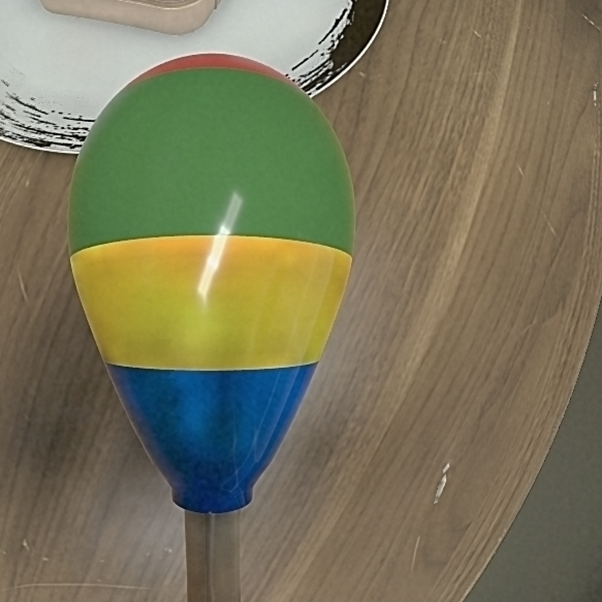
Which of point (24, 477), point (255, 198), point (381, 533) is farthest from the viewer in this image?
point (381, 533)

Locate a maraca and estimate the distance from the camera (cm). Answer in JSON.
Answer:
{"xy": [254, 219], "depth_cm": 5.8}

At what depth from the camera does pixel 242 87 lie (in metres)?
0.060

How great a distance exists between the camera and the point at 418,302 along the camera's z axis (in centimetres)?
19.3

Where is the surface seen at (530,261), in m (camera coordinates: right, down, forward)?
(0.125, -0.022, 0.208)

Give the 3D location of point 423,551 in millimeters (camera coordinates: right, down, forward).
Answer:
(70, 130, 192)

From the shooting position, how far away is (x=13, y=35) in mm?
153

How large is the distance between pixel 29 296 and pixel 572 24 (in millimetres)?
399

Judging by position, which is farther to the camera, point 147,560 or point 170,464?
point 147,560

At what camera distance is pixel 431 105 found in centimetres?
19.9

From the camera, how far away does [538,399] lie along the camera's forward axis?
0.682 ft

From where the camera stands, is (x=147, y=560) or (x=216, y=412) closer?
(x=216, y=412)

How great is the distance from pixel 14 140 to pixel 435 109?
0.200 meters

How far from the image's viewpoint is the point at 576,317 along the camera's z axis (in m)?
0.215

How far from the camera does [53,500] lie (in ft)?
0.509

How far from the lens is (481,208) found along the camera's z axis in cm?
20.2

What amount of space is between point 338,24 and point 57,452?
24.4cm

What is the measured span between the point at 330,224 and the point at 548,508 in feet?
5.476
